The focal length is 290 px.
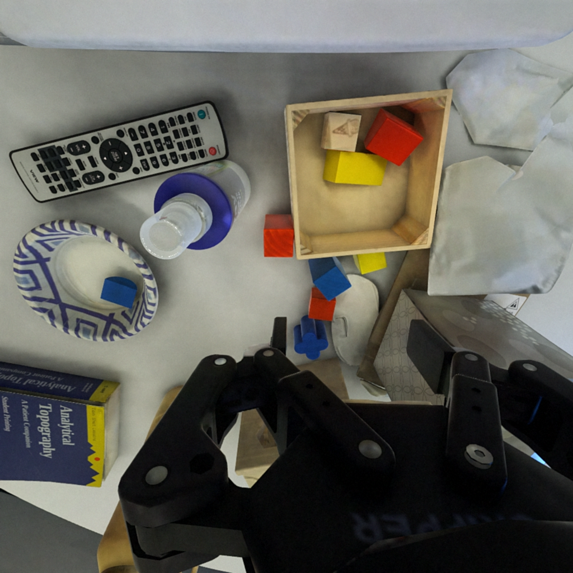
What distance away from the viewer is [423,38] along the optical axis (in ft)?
0.547

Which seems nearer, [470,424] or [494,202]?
[470,424]

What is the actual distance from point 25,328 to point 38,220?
16.1 centimetres

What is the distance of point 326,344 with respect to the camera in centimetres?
36.6

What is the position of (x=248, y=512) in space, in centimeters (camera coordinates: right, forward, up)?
(-0.8, 6.5, -4.9)

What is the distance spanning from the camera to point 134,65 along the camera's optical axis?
0.267 meters

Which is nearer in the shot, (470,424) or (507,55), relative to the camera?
(470,424)

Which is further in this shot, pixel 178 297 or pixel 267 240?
pixel 178 297

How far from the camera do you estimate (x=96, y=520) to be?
61.0cm

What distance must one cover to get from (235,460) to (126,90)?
561 mm

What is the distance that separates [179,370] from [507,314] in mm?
417

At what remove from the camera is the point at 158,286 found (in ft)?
1.211

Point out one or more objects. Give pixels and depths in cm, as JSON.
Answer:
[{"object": "white crumpled sheet", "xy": [484, 267], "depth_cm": 27.0}, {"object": "purple spray bottle", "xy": [217, 195], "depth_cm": 18.7}, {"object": "patterned bowl", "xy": [57, 248], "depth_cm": 33.1}, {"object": "remote", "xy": [50, 172], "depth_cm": 28.5}]

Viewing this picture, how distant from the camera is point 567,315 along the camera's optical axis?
0.404 m

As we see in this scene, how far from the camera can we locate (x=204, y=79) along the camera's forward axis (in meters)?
0.274

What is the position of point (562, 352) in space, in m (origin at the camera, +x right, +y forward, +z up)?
(0.234, 0.250, -0.056)

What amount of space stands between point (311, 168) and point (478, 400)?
0.894 feet

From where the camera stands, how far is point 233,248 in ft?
1.144
